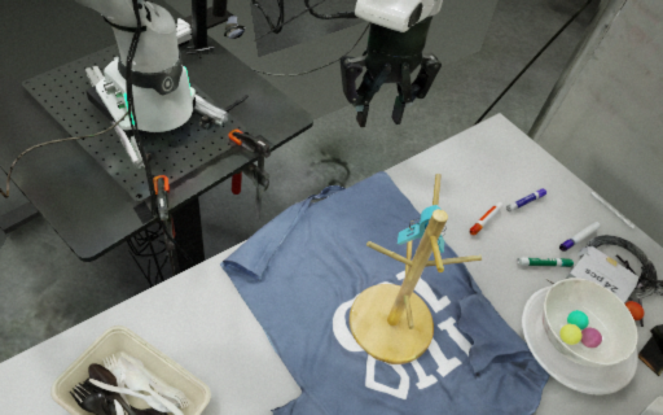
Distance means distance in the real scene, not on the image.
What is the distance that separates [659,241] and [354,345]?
4.612 feet

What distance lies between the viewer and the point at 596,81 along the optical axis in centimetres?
181.8

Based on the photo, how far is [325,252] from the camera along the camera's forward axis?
3.714 ft

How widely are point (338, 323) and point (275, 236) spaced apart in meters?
0.228

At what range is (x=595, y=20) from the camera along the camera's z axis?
5.576 feet

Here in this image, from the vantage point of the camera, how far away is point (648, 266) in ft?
3.960

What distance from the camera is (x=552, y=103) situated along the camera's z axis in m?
1.961

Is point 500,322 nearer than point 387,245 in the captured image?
Yes

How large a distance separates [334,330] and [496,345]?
1.012 feet

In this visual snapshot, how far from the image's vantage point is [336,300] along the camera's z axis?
1063 millimetres

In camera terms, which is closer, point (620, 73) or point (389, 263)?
point (389, 263)

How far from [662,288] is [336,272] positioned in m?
0.715

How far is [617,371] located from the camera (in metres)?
1.035

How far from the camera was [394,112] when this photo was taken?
798 millimetres

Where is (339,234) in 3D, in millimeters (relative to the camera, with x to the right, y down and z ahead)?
(18, 57, 1162)

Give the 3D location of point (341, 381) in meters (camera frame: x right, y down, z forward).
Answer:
(0.017, 0.310, 0.963)

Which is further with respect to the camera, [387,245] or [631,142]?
[631,142]

